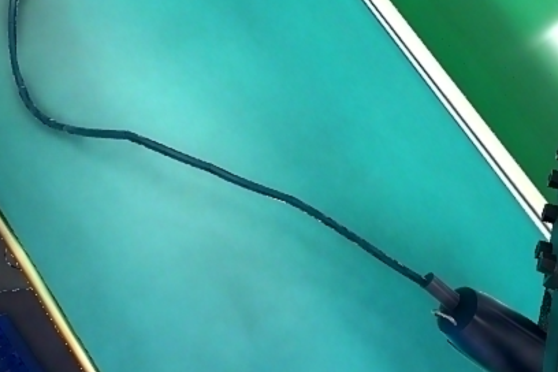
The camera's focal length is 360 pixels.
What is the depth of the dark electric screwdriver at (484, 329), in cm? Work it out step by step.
Actual span ~ 3.9 cm
Endpoints: (466, 358), (502, 303)
Span in the image = sqrt((502 - 466)**2 + (358 - 303)**2) = 66 px
Depth = focal length * actual span / span in the image = 360 * 3.9 / 66 = 21.3 cm
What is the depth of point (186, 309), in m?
0.259
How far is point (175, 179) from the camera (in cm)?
28.0
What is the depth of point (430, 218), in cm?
32.4
